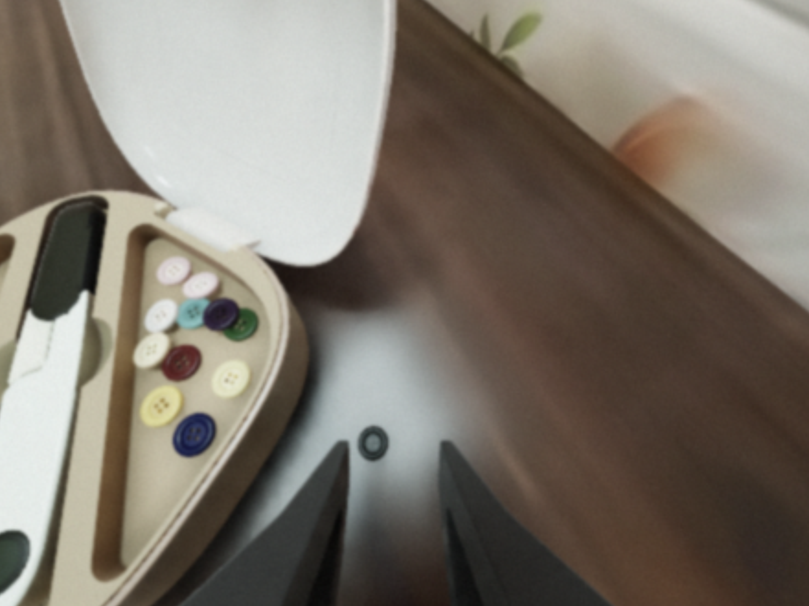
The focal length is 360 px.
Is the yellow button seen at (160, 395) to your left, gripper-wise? Yes.
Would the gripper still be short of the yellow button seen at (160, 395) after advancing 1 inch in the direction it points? No.
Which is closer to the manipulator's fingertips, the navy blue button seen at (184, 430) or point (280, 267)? The navy blue button seen at (184, 430).
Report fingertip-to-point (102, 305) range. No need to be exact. 4 inches.
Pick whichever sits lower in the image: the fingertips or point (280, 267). The fingertips.
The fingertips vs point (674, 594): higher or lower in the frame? Higher.
